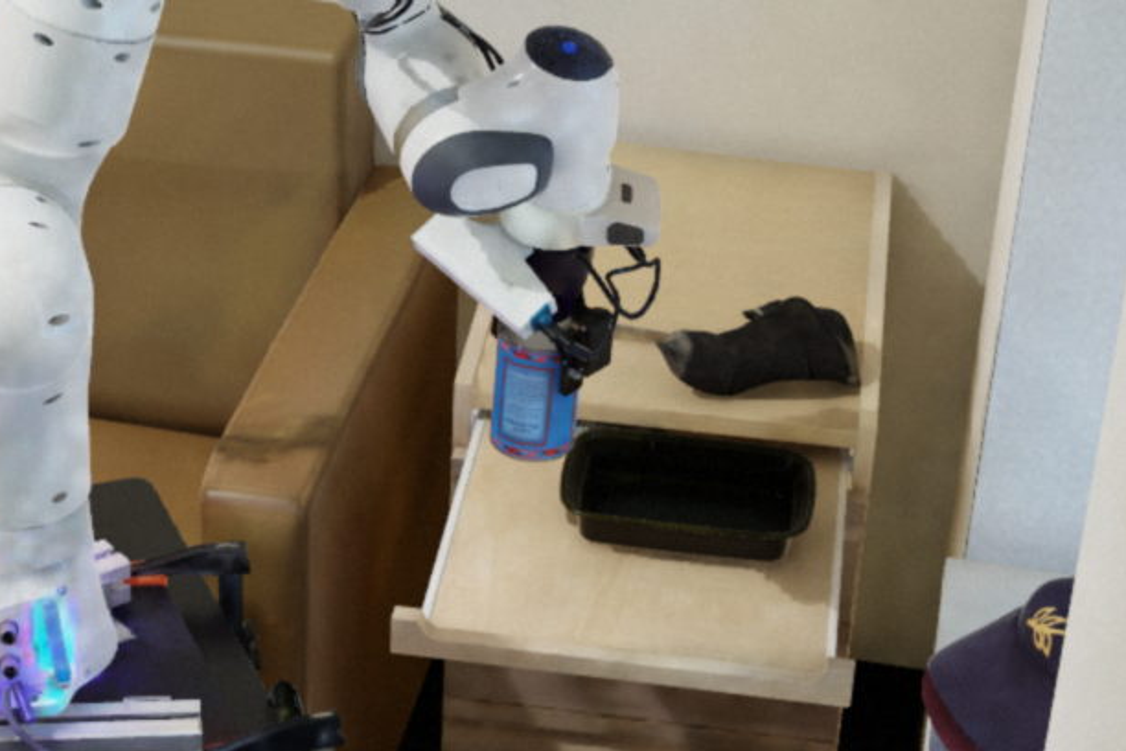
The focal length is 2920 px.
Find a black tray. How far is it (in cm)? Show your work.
Pixel: (760, 523)
Opposite edges: (559, 480), (814, 508)
Apparent size = √((814 - 559)² + (508 - 480)²) = 257 px
Real size ≈ 22.5 cm
Depth = focal length × real size / apparent size = 2920 × 22.5 / 257 = 255.6 cm
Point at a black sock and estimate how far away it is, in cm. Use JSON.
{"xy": [757, 350], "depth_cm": 270.0}
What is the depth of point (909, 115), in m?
3.086
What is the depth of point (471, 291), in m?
2.333
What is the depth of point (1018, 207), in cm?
225.6
